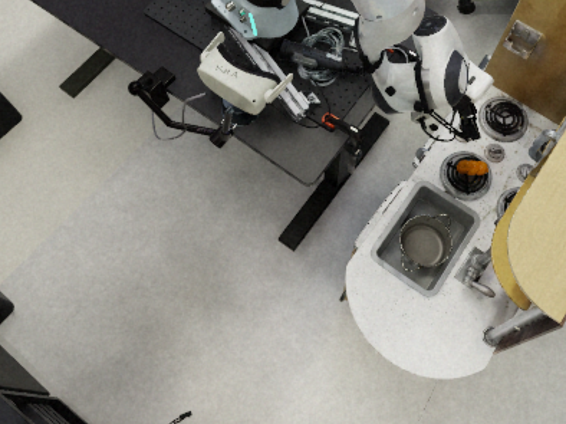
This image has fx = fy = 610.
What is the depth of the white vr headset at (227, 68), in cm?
141.6
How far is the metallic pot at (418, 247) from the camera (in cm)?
154.2
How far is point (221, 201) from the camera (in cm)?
210.8
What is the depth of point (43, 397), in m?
1.692
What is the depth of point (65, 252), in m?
2.014
